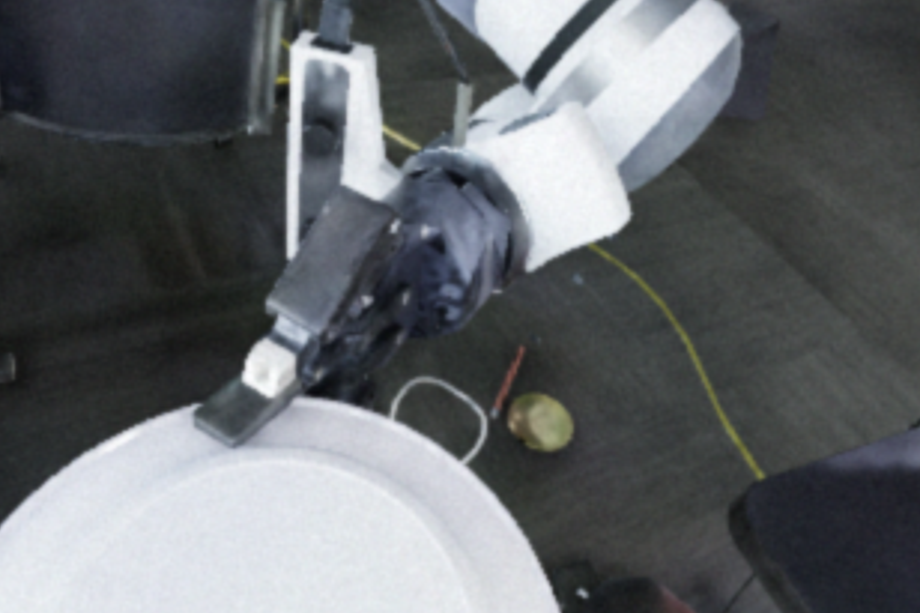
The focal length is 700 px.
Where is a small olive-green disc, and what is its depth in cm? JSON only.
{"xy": [533, 417], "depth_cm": 130.1}
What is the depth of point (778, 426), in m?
1.424
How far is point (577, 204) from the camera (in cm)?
33.2
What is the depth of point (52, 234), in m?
1.379
